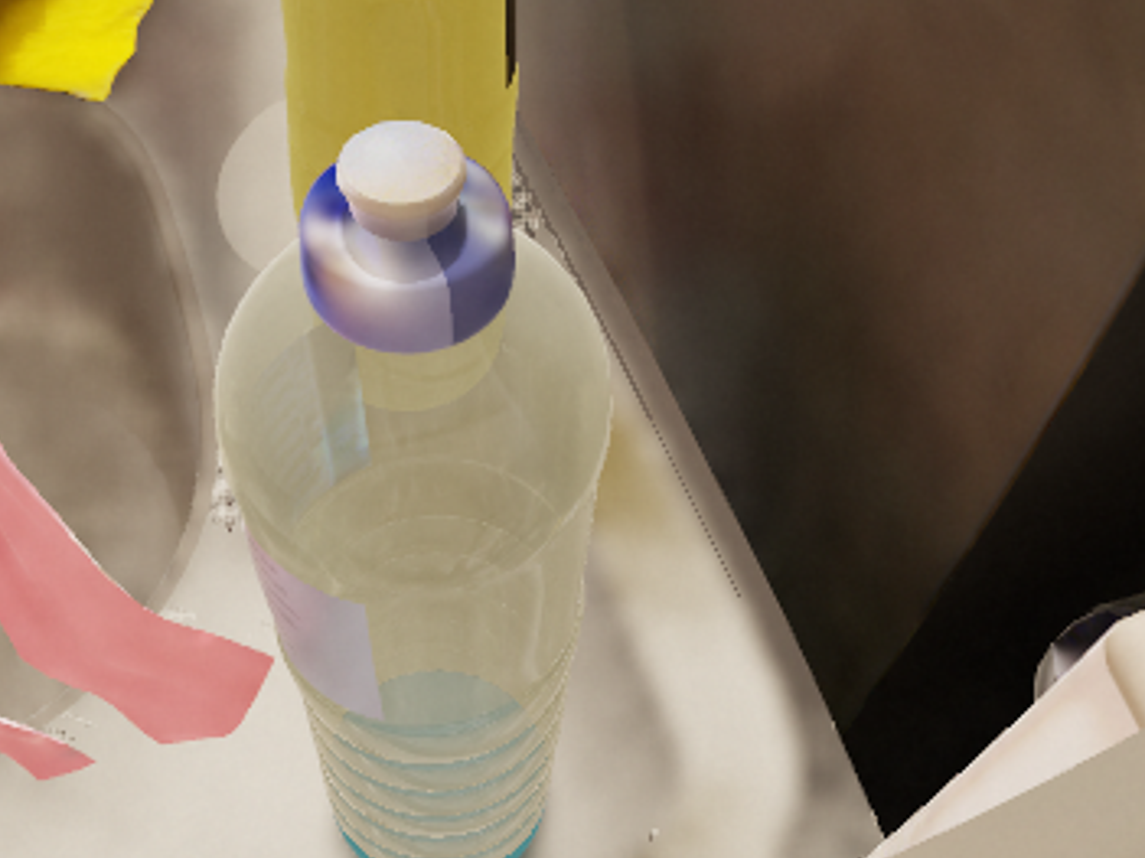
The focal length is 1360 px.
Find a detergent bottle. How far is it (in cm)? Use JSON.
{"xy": [380, 618], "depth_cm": 20.4}
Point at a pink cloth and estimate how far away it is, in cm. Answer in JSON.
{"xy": [171, 683], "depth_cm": 21.4}
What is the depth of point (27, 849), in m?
0.35
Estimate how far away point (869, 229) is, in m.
0.42
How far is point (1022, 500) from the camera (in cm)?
40.0
